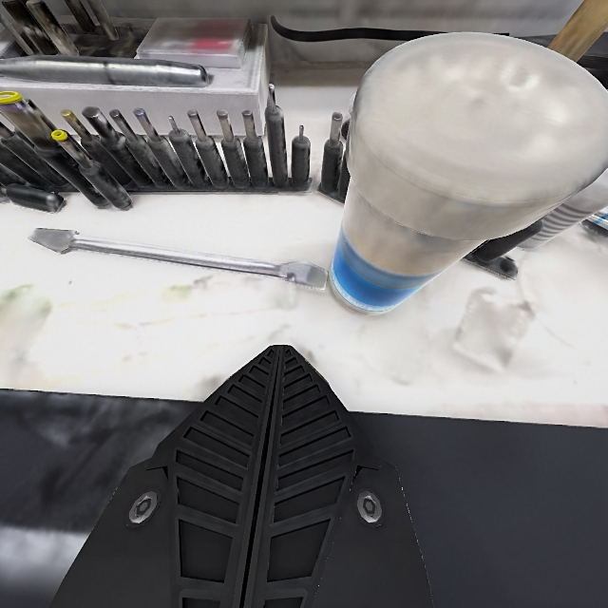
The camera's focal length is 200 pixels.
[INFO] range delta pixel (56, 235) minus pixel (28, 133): 2.6 cm.
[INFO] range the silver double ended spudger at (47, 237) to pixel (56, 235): 0.5 cm.
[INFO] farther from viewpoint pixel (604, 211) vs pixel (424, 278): Pixel (604, 211).
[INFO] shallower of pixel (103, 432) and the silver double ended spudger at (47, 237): Pixel (103, 432).
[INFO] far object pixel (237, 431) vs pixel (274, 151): Pixel (274, 151).
